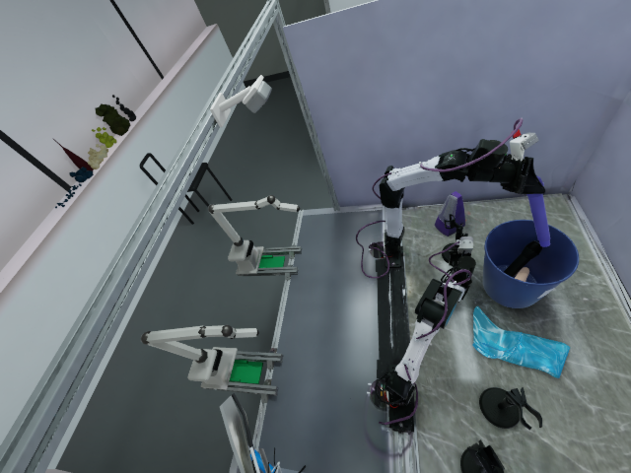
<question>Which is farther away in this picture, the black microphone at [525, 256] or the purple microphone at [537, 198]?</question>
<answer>black microphone</answer>
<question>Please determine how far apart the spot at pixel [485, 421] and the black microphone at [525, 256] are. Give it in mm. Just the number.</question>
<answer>568</answer>
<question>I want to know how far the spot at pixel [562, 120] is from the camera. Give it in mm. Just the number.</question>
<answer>1096</answer>
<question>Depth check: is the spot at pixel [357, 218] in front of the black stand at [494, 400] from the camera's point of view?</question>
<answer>No.</answer>
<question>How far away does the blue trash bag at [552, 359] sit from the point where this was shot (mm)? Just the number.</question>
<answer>974</answer>
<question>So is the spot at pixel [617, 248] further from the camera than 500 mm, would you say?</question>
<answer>Yes.</answer>
